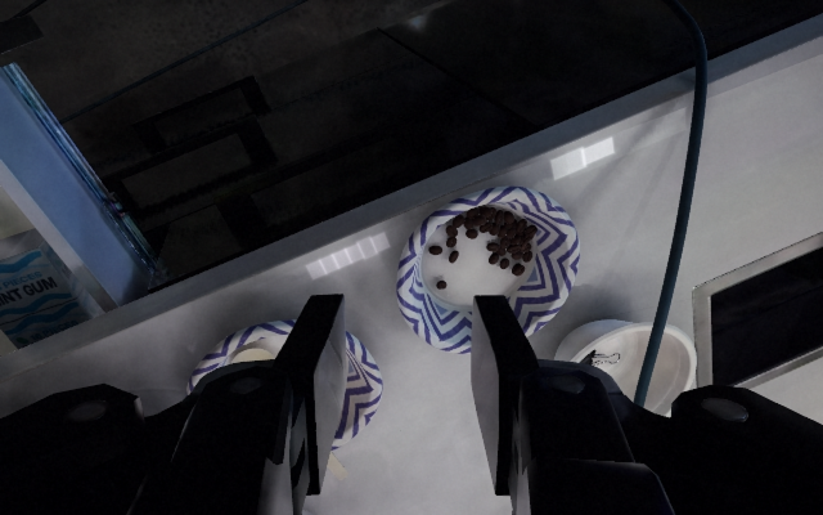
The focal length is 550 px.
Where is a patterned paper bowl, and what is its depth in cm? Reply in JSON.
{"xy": [455, 301], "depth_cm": 47.3}
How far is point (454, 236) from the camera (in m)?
0.433
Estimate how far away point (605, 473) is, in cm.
4.9
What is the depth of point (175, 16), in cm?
106.7
